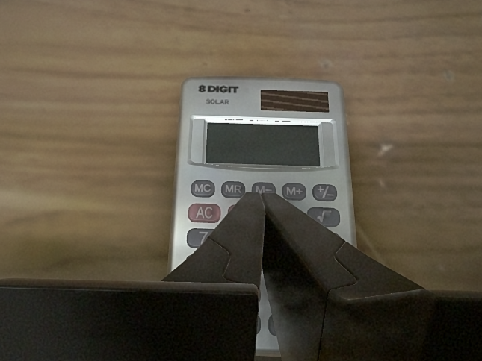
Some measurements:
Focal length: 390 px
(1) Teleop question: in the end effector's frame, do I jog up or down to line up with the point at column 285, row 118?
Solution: Move the gripper up.
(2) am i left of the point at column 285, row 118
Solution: Yes.
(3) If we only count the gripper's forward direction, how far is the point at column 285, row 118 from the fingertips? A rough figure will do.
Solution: 3 centimetres along the approach axis.
